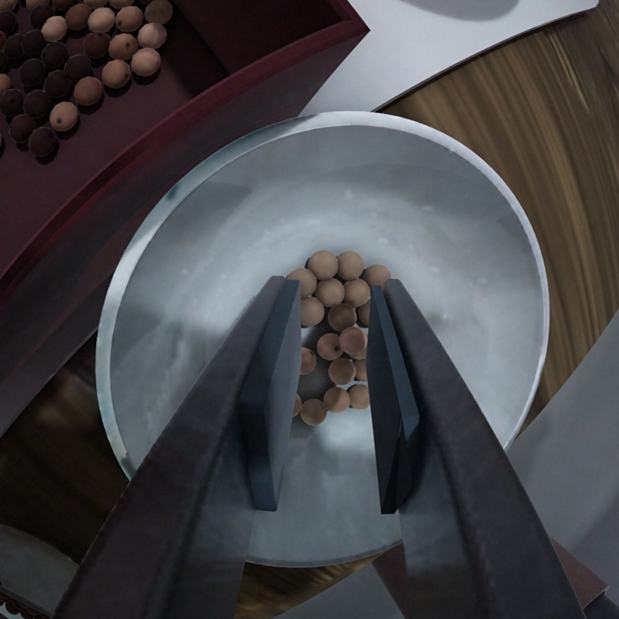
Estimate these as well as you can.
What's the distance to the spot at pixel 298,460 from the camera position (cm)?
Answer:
Close to 10.6 centimetres.
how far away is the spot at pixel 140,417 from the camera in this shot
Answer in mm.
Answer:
Close to 68 millimetres.
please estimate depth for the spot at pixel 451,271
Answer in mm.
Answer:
101 millimetres.
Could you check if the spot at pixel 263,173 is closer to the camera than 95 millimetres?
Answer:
Yes
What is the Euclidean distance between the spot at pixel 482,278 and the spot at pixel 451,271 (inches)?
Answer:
Straight line: 0.4 inches.
